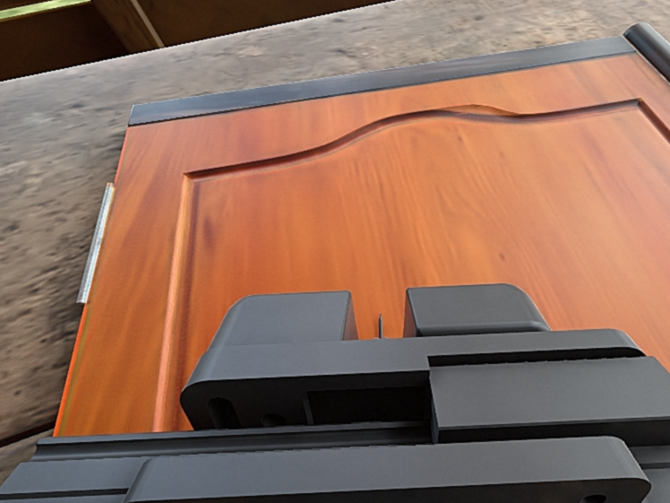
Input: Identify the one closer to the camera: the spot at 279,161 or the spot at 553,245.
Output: The spot at 553,245.
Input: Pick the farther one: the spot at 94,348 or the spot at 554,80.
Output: The spot at 554,80.
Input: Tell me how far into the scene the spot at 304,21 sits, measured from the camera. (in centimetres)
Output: 32.5 cm.
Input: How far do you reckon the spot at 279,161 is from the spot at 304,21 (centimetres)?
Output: 20.4 cm.
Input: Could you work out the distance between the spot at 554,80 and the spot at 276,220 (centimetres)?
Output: 24.1 cm.
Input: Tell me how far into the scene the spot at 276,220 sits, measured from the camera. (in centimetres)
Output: 20.5 cm.
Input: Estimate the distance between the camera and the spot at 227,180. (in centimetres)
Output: 22.3 cm.
